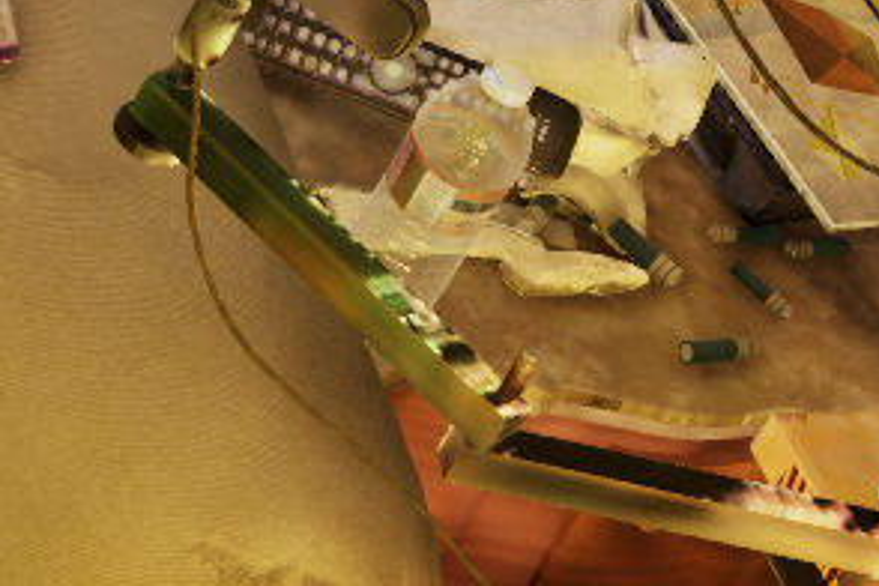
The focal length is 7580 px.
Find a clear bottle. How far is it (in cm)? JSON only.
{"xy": [464, 136], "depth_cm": 412.4}
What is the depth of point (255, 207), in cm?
356.6
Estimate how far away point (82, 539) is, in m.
3.847
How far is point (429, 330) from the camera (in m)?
3.537
